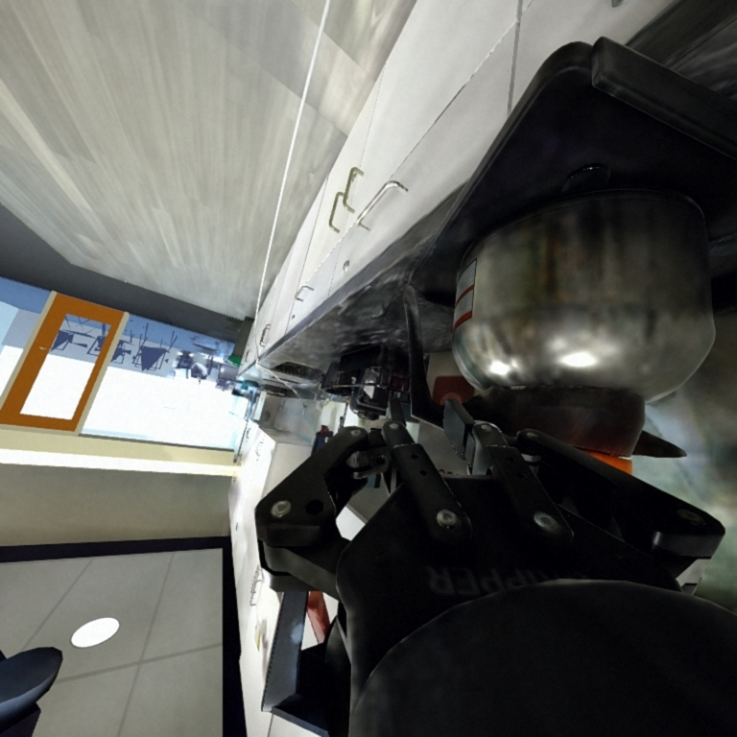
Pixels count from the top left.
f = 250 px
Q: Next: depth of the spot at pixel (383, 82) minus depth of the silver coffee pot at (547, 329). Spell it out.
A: Four hundred ninety-six millimetres.
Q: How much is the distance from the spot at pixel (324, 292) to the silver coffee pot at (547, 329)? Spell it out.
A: Five hundred one millimetres.
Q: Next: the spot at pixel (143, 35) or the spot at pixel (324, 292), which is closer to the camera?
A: The spot at pixel (324, 292).
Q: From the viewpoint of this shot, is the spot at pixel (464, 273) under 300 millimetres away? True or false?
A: True.
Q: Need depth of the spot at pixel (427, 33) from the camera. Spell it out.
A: Four hundred fifty-four millimetres.
